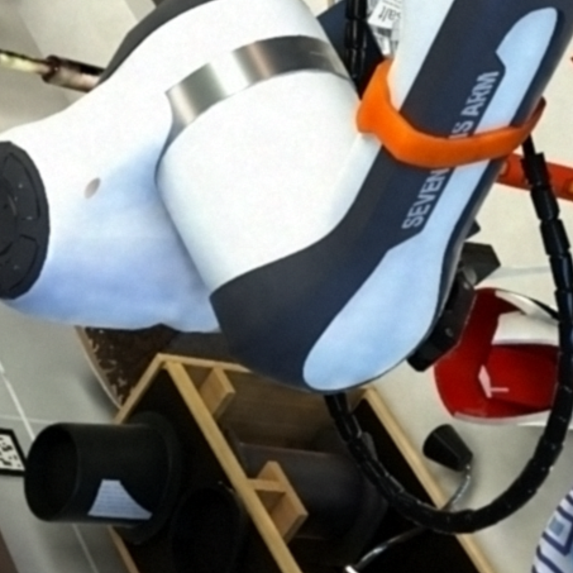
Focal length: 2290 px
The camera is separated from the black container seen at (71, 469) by 1.53 metres.
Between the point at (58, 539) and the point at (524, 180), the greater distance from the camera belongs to the point at (58, 539).
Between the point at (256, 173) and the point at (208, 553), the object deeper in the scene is the point at (208, 553).
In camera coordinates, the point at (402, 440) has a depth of 1.65 metres.
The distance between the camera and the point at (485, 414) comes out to 1.48 metres.
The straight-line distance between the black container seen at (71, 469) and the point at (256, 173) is 0.64 metres.
